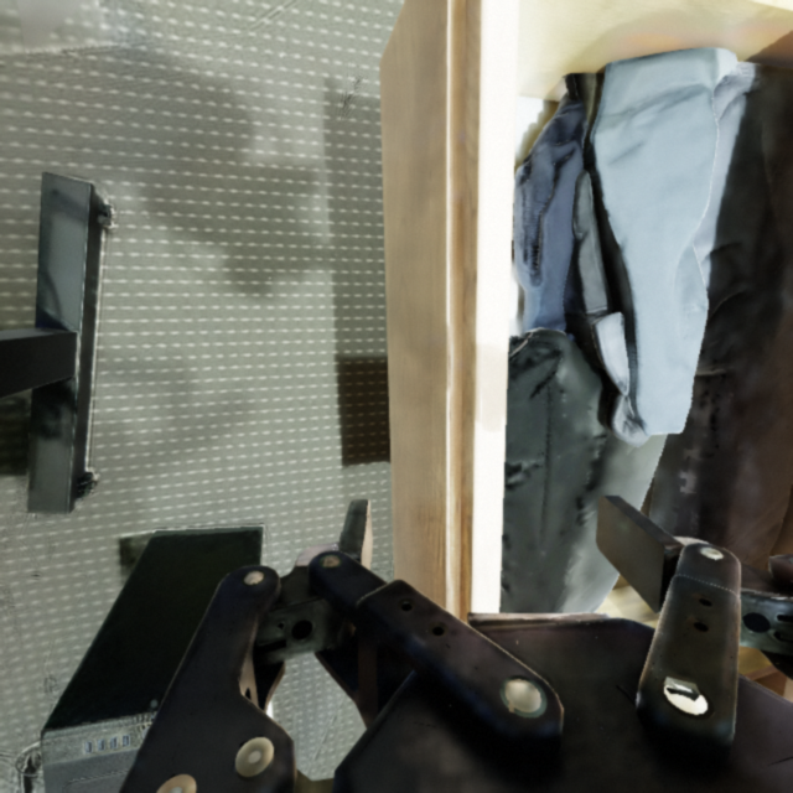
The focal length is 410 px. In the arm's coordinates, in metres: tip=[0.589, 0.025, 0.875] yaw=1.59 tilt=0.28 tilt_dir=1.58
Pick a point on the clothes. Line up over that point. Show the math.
Clothes: pixel (658, 206)
Spot straight below the gripper: (316, 348)
Offset right in the picture ≈ 0.223 m
Offset up in the picture ≈ 0.154 m
Picture right, in the arm's axes = (cos(yaw), sin(yaw)) = (cos(1.59), sin(1.59)) = (-0.019, 1.000)
Picture up, in the arm's axes = (-sin(yaw), cos(yaw)) = (-1.000, -0.019)
Move = offset right × picture right + offset up × picture up = 0.223 × (-0.019, 1.000) + 0.154 × (-1.000, -0.019) = (-0.158, 0.220) m
Goal = tip + move = (0.589, 0.025) + (-0.158, 0.220) = (0.431, 0.245) m
Distance to move = √((-0.158)² + 0.220²) = 0.271 m
Lined up to begin with (within 0.02 m)? 0.271 ≥ 0.02, so no
